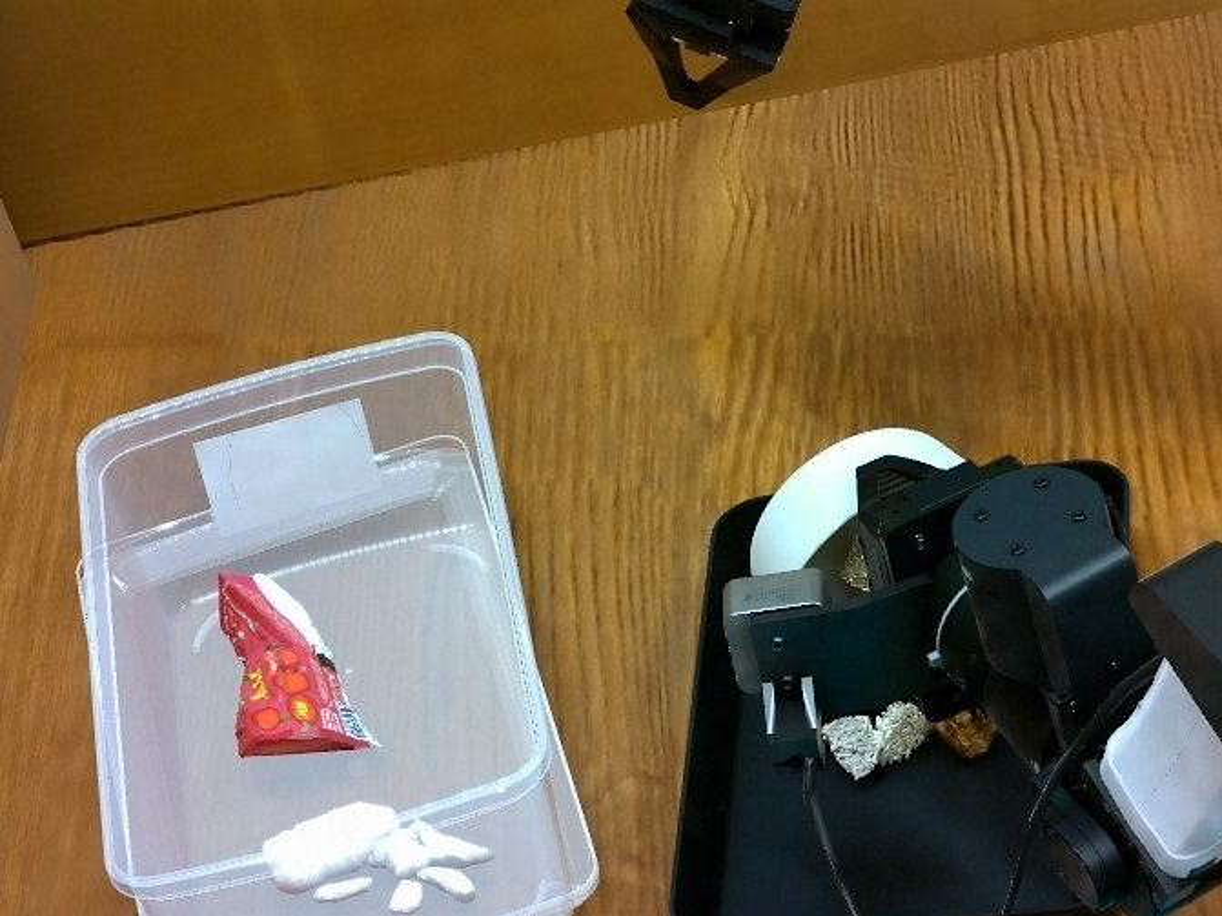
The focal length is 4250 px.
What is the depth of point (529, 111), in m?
2.201
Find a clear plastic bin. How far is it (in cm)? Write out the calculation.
Pixel: (305, 468)
Endpoints: (95, 726), (531, 638)
Span in the image = √((531 − 95)² + (726 − 638)²) = 445 px
Real span ≈ 18.8 cm
Depth = focal length × real span ÷ span in the image = 4250 × 18.8 ÷ 445 = 179.6 cm
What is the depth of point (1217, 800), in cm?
144.4
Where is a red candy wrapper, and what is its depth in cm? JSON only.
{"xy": [272, 685], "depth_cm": 187.5}
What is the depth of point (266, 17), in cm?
215.8
